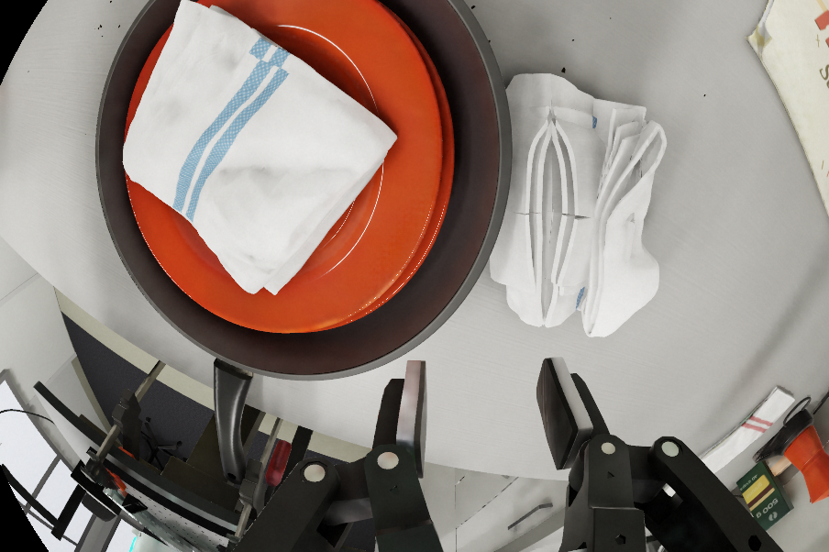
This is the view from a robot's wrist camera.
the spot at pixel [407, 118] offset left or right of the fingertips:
Left by 35 millimetres.
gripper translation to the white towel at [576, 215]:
Right by 60 millimetres; up by 41 millimetres; forward by 80 millimetres.
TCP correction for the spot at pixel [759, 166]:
Right by 282 millimetres; up by 95 millimetres.
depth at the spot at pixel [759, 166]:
198 millimetres.
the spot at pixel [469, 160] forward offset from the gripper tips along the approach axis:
111 millimetres.
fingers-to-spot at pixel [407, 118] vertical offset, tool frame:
Up by 92 millimetres.
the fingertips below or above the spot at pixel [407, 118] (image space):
Below.
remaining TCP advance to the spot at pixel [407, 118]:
96 millimetres.
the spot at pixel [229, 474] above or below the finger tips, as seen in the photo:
Below.
